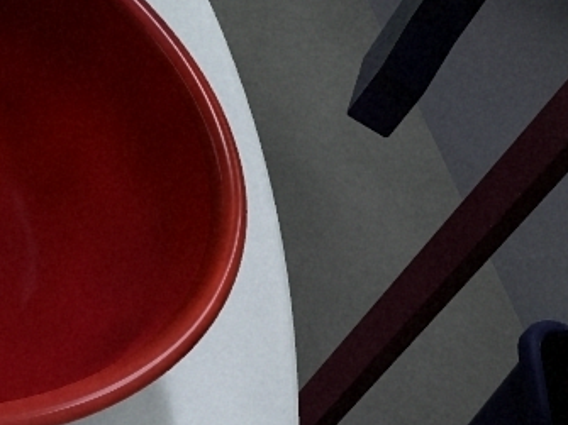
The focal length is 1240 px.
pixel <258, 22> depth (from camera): 1.89m.
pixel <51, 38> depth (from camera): 0.31m.
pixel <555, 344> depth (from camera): 1.07m.
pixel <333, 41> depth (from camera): 1.97m.
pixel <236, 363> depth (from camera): 0.32m.
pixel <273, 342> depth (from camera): 0.33m.
